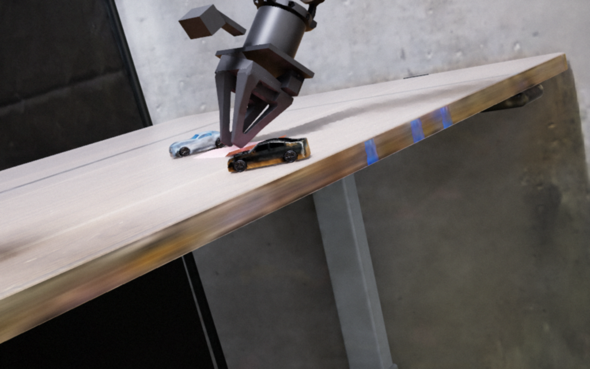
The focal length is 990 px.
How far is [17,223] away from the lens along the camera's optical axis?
854 millimetres

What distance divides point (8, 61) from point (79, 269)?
1.03 m

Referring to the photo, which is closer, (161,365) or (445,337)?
(445,337)

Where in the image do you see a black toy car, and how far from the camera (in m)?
[281, 153], 0.863 m

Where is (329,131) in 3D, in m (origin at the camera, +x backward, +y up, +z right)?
(-1.050, 0.057, 0.036)

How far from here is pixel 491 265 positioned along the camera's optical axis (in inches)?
62.03

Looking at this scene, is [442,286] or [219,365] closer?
[442,286]

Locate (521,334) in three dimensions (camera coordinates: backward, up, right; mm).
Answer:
(-1576, -239, 361)

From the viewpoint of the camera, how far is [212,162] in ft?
3.27

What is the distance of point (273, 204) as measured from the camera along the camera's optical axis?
2.575 feet

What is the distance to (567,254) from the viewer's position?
150.3 centimetres

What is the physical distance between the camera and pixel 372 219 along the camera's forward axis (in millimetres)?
1674

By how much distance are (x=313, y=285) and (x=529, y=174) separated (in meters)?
0.46

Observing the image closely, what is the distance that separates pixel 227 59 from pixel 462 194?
62.0 centimetres

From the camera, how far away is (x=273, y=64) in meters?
1.06

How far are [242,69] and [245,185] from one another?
0.922 ft

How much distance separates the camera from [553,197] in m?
1.49

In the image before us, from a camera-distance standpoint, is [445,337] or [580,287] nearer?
[580,287]
